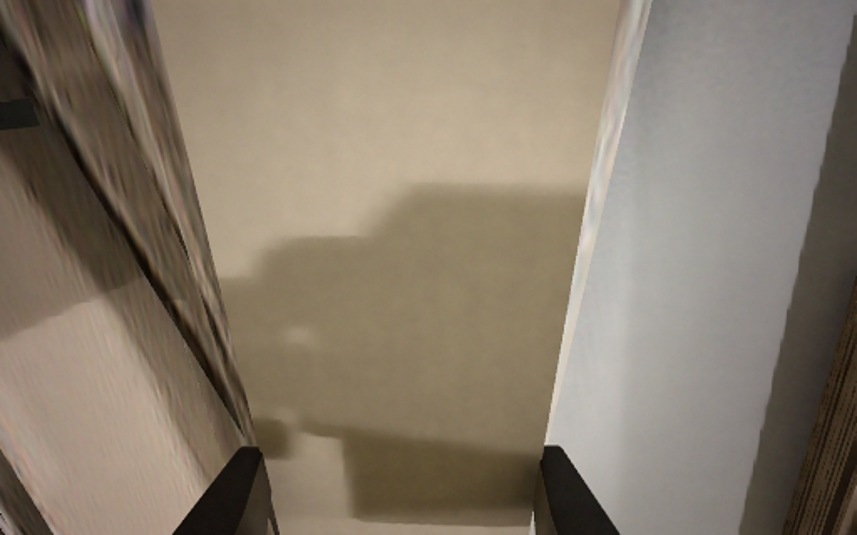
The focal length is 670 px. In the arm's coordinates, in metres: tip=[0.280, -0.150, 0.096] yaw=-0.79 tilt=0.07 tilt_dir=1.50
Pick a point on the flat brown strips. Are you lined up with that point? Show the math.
Flat brown strips: pixel (849, 457)
Spot straight below the gripper: (406, 372)
Gap right in the image ≈ 0.105 m
Gap up in the image ≈ -0.036 m
Image right, in the arm's axes = (cos(yaw), sin(yaw)) = (cos(-0.79), sin(-0.79)) = (0.704, -0.710)
Image up, in the arm's axes = (-sin(yaw), cos(yaw)) = (0.710, 0.704)
Move = gap right · image right + gap up · image up = 0.105 · (0.704, -0.710) + (-0.036) · (0.710, 0.704) = (0.048, -0.100) m
New position = tip + move = (0.280, -0.150) + (0.048, -0.100) = (0.328, -0.250) m
Length of the move = √(0.048² + (-0.100)²) = 0.111 m
Lined up (within 0.02 m)? 0.111 ≥ 0.02, so no
